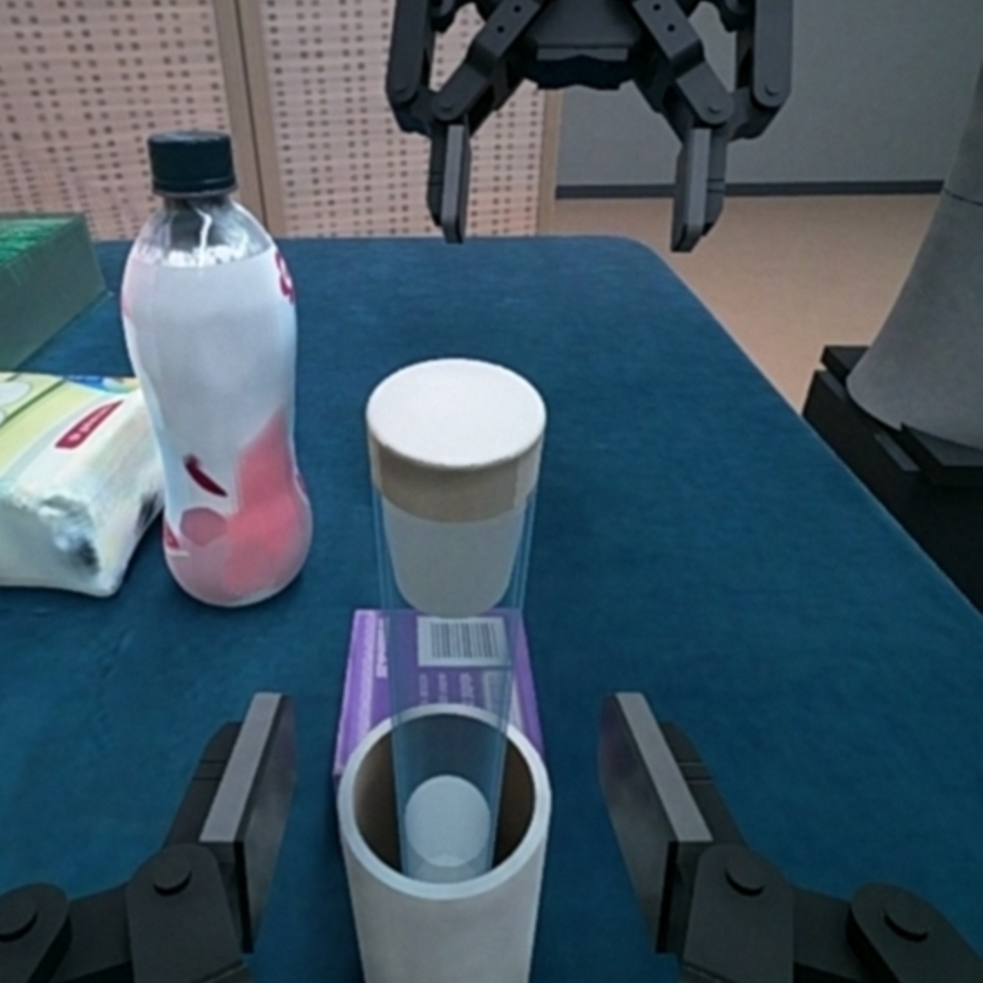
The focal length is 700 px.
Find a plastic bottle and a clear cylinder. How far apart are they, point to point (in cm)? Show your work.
Plastic bottle: at (206, 321), depth: about 25.8 cm
Clear cylinder: at (455, 769), depth: about 11.4 cm
Gap in the image plane: about 12.8 cm
Depth gap = 25.8 - 11.4 = 14.4 cm
Total distance = sqrt(gap in the image plane^2 + depth gap^2) = sqrt(12.8^2 + 14.4^2) = 19.3 cm
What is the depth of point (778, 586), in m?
0.346
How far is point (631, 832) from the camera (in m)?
0.121
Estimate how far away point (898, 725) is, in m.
0.279
